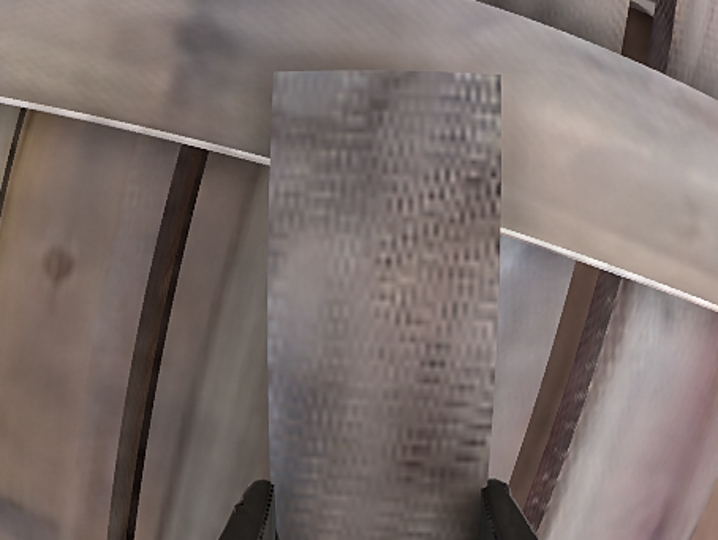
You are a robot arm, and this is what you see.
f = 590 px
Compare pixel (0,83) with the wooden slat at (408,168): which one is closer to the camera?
Should be the wooden slat at (408,168).
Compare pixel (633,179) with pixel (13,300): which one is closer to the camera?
Should be pixel (633,179).
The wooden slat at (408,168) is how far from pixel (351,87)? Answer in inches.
I'd say 0.7 in.
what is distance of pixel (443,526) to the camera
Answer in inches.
Somewhere near 4.0 in.
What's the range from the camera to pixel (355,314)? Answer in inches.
That's 4.0 in.
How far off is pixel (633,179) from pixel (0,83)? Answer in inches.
The distance is about 6.4 in.
